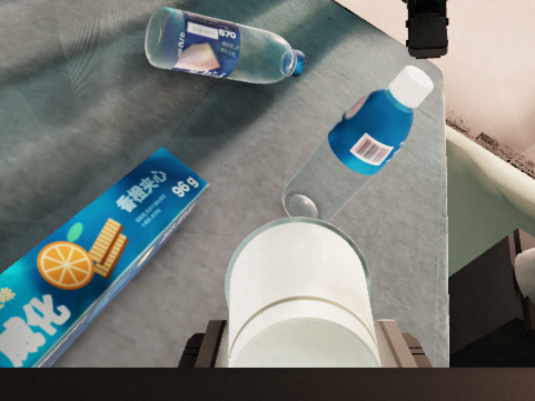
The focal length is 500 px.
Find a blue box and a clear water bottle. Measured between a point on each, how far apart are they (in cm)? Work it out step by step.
Blue box: pixel (26, 298), depth: about 29.9 cm
Clear water bottle: pixel (237, 43), depth: about 57.3 cm
Difference across the image: about 22.7 cm
Depth difference = 57.3 - 29.9 = 27.4 cm
Distance = sqrt(difference across the image^2 + depth difference^2) = sqrt(22.7^2 + 27.4^2) = 35.6 cm
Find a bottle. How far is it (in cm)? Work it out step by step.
Location: (356, 132)
Edge pixels: (324, 136), (374, 176)
Size in the image = sqrt((374 - 324)^2 + (176 - 136)^2) = 64 px
Actual size: about 5.9 cm
Distance = focal length * actual size / size in the image = 500 * 5.9 / 64 = 46.1 cm
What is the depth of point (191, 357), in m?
0.175
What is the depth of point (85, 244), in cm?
33.9
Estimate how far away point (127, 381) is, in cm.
4.4
